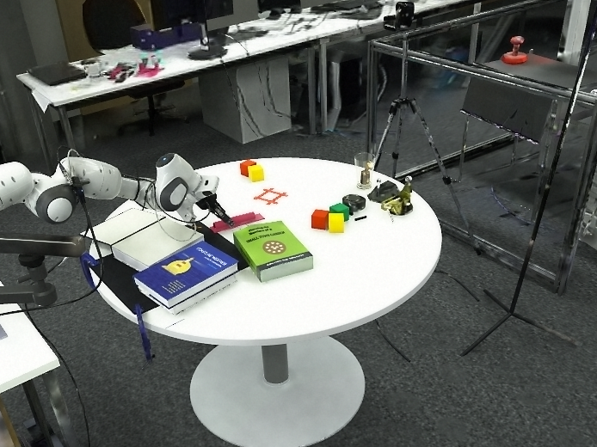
Query: Longest visible extent of the blue book at 169,287? I need it in metres.
Result: 0.27 m
Query: Tell me how far into the scene the blue book at 169,287 sits, measured from the camera. I need it in metres.
Result: 1.83 m
Query: How distant is the green book at 288,257 from the blue book at 169,287? I need it in metres.
Result: 0.38 m
